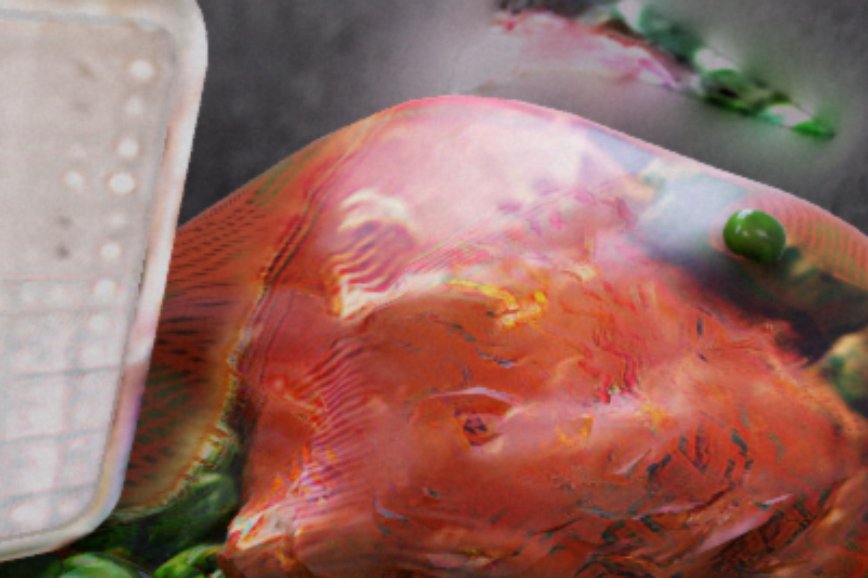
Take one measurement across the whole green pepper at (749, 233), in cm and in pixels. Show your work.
True size ≈ 5.1 cm
Edge pixels: (724, 227), (785, 242)
Size in pixels = √((785 - 724)² + (242 - 227)²) = 63 px
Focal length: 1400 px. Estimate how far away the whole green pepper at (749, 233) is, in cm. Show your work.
Distance from the camera = focal length × true size / size in pixels = 1400 × 5.1 / 63 = 113.3 cm
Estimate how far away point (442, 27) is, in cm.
167.8
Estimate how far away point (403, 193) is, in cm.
104.7
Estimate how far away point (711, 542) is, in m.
0.941
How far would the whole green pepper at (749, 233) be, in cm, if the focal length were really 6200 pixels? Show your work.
Distance from the camera = focal length × true size / size in pixels = 6200 × 5.1 / 63 = 501.9 cm
